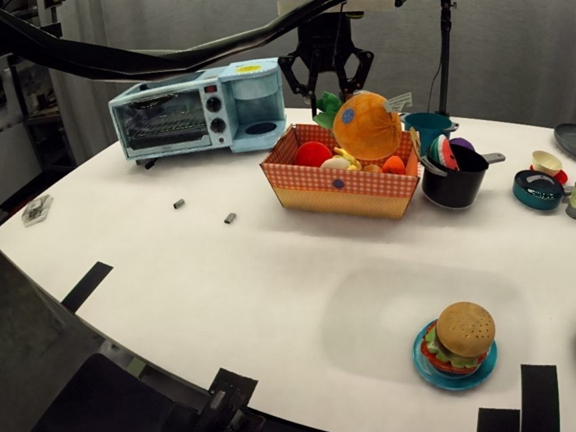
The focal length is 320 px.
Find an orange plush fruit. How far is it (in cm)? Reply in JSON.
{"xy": [359, 130], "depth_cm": 37.1}
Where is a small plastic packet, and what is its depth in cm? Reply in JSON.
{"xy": [38, 214], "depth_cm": 62.7}
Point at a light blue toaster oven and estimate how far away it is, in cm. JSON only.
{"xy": [246, 101], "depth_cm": 84.6}
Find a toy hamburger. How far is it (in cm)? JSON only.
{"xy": [463, 344], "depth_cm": 25.9}
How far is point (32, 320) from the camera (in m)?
1.14
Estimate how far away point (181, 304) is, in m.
0.40
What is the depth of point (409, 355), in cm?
31.6
